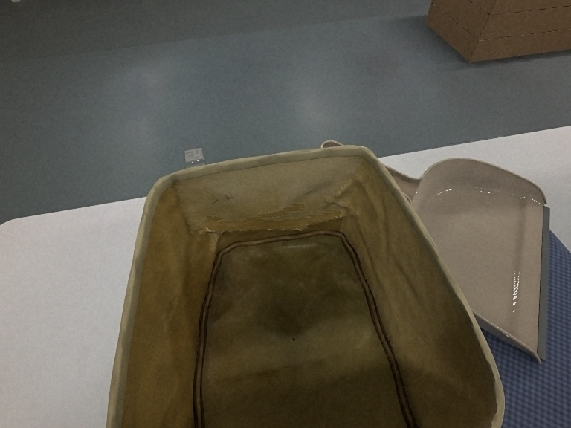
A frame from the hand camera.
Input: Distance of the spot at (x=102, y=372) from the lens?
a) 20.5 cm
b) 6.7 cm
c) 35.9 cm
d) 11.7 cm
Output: c) 35.9 cm
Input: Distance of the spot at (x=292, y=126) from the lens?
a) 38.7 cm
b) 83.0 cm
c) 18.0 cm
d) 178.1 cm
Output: d) 178.1 cm
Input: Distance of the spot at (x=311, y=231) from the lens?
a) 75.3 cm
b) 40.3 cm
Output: b) 40.3 cm
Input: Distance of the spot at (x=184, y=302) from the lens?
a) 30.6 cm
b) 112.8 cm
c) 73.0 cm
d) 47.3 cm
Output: a) 30.6 cm
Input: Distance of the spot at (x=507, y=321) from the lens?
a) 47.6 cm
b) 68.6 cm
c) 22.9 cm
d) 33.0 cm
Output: d) 33.0 cm
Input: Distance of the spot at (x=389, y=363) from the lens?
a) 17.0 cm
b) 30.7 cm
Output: b) 30.7 cm
